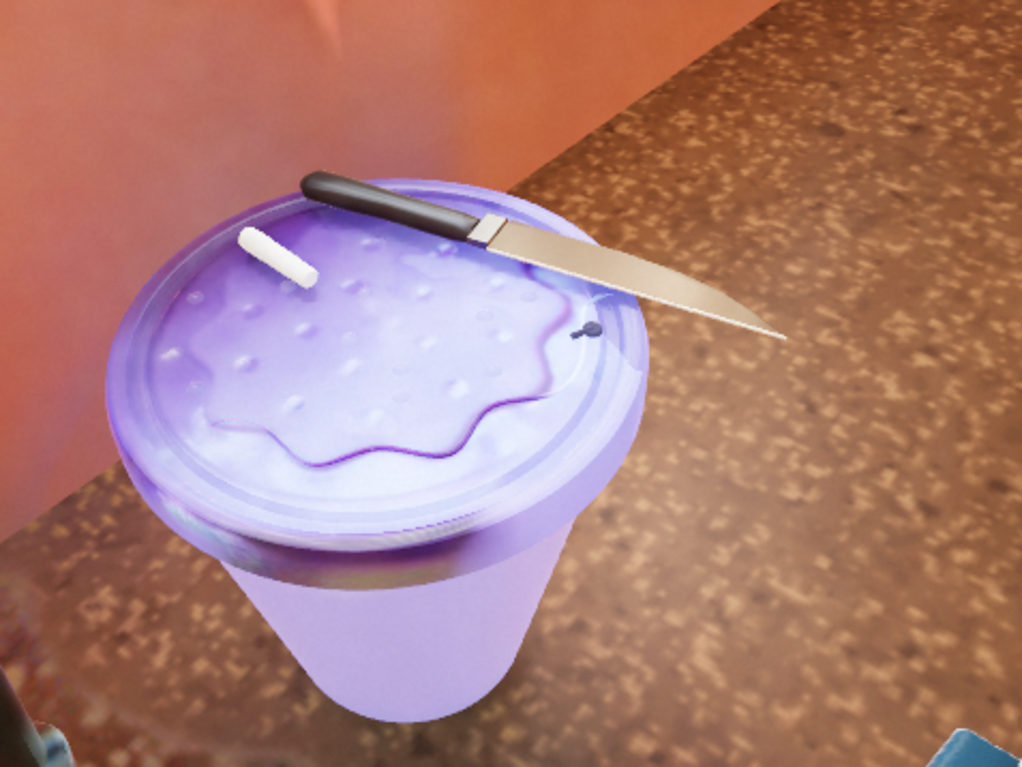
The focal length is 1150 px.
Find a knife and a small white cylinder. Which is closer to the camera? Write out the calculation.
Knife: pixel (720, 305), depth ≈ 47.1 cm
Small white cylinder: pixel (266, 251), depth ≈ 52.1 cm
Comparison: 47.1 < 52.1
Closer: knife
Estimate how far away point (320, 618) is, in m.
0.486
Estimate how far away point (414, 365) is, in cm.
47.6
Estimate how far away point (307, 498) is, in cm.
43.1
